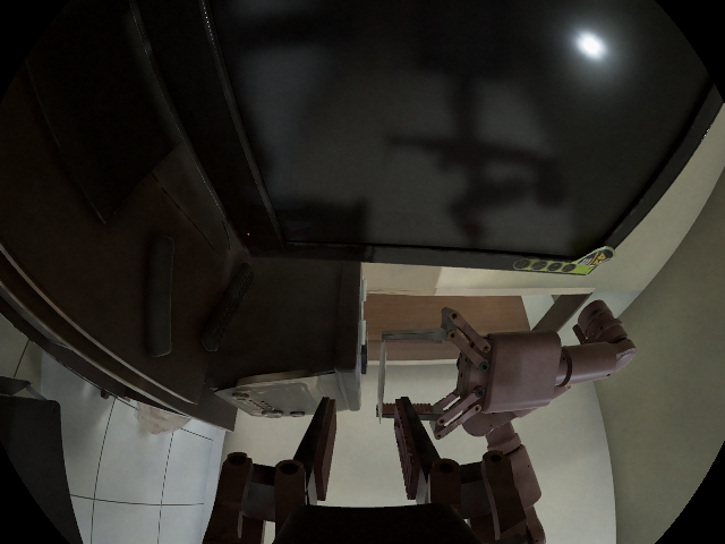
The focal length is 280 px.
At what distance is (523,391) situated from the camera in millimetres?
230

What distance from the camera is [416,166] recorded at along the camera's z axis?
27.8cm

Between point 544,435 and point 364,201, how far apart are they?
1.860m

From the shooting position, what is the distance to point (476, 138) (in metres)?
0.238

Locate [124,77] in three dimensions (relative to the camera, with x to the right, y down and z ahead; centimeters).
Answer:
(-23.1, -18.8, 14.5)

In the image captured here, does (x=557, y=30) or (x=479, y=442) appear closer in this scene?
(x=557, y=30)

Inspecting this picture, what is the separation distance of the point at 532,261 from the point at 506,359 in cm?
23.9

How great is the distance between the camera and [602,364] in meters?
0.223

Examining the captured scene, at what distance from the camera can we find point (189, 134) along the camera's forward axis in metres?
0.236

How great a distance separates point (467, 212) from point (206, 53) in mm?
341

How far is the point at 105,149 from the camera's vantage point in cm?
15.3

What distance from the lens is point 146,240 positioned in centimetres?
24.1

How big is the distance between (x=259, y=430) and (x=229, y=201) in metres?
1.538

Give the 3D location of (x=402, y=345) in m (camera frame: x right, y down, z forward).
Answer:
(0.255, 0.463, 1.692)

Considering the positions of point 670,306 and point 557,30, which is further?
point 670,306

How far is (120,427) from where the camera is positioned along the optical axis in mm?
643

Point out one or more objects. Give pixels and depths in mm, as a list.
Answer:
- long black remote [212, 342]: 354 mm
- dark grey rounded bar [159, 268]: 247 mm
